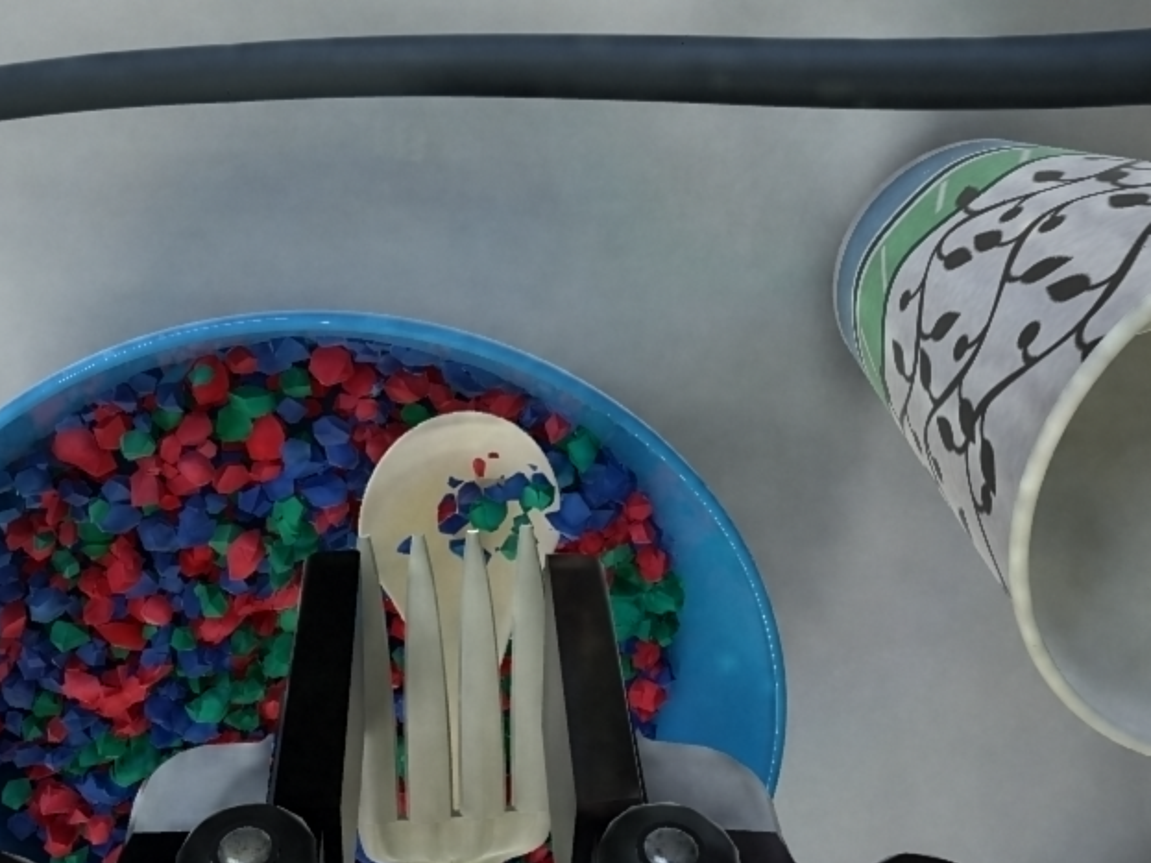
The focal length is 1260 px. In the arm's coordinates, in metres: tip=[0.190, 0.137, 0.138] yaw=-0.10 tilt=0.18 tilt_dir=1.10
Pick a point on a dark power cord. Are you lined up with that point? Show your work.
Dark power cord: at (654, 60)
Where the gripper would land: (417, 347)
Offset right in the picture ≈ 0.027 m
Offset up in the picture ≈ 0.060 m
Picture right, in the arm's axes = (cos(yaw), sin(yaw)) = (cos(-0.10), sin(-0.10)) = (0.995, -0.100)
Picture up, in the arm's axes = (-sin(yaw), cos(yaw)) = (0.100, 0.995)
Move = offset right × picture right + offset up × picture up = 0.027 × (0.995, -0.100) + 0.060 × (0.100, 0.995) = (0.033, 0.057) m
Goal = tip + move = (0.190, 0.137) + (0.033, 0.057) = (0.223, 0.194) m
Length of the move = √(0.033² + 0.057²) = 0.066 m
Lined up (within 0.02 m)? 0.066 ≥ 0.02, so no
